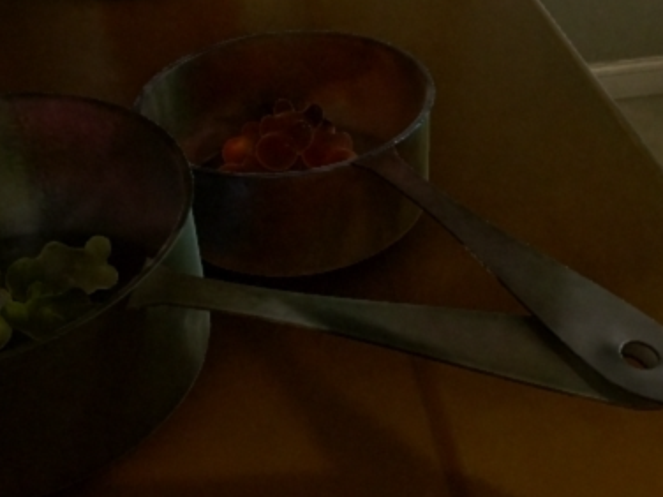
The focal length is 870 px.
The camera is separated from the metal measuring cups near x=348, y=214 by 19.5 cm.
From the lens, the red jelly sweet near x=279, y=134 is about 21.9 cm away.
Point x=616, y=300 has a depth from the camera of 15.1 cm.
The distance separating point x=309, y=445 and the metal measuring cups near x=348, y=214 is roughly 5.3 cm.
